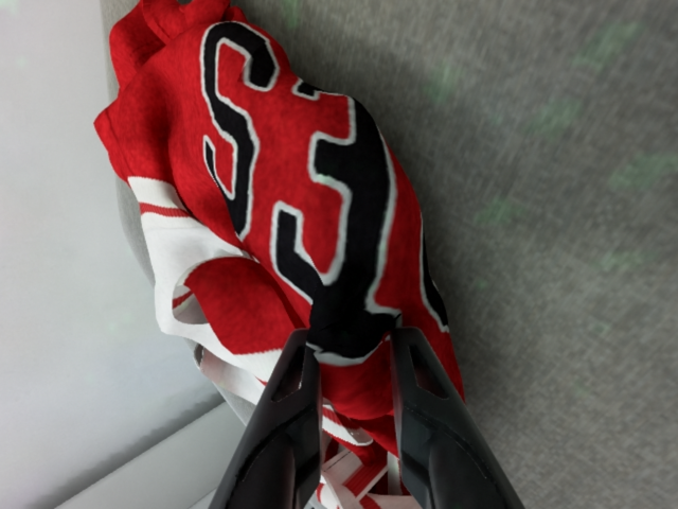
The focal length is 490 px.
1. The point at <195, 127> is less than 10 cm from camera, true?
No.
